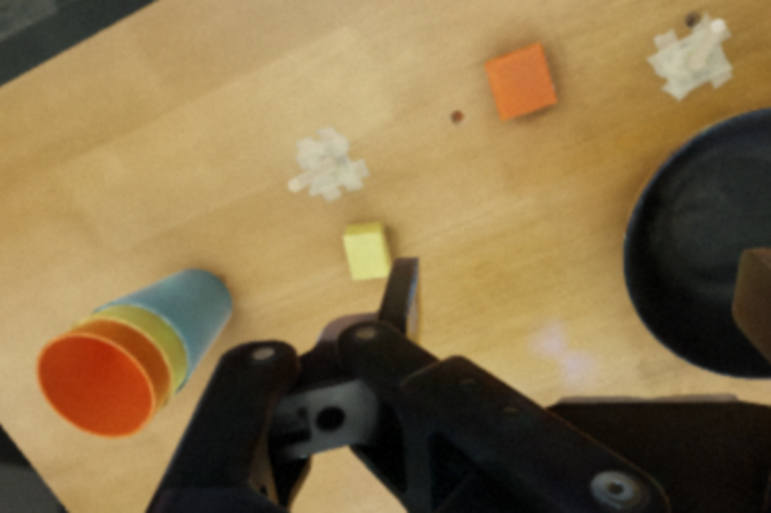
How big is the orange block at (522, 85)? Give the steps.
Physical size ≈ 3.9 cm
Endpoints: (511, 51), (531, 112)
Size in the image = √((531 − 511)² + (112 − 51)²) = 64 px
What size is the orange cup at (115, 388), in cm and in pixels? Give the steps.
Physical size ≈ 7.6 cm
Endpoints: (61, 335), (149, 422)
Size in the image = √((149 − 61)² + (422 − 335)²) = 124 px
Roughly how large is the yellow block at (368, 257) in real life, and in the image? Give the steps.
Physical size ≈ 3.8 cm
Endpoints: (362, 225), (372, 277)
Size in the image = √((372 − 362)² + (277 − 225)²) = 53 px
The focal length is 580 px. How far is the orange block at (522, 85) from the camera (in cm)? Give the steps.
Depth = focal length × physical size / size in the image = 580 × 3.9 / 64 = 35.3 cm
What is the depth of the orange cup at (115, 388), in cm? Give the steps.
Depth = focal length × physical size / size in the image = 580 × 7.6 / 124 = 35.5 cm
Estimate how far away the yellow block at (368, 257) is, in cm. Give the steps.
Depth = focal length × physical size / size in the image = 580 × 3.8 / 53 = 41.6 cm
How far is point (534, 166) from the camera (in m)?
0.400
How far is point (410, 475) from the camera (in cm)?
9.9
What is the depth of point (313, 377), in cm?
10.8
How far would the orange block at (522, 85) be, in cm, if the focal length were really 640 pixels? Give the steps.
Depth = focal length × physical size / size in the image = 640 × 3.9 / 64 = 39.0 cm
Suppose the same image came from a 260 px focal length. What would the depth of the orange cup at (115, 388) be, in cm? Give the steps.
Depth = focal length × physical size / size in the image = 260 × 7.6 / 124 = 15.9 cm
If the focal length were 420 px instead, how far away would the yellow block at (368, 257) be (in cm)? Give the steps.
Depth = focal length × physical size / size in the image = 420 × 3.8 / 53 = 30.1 cm
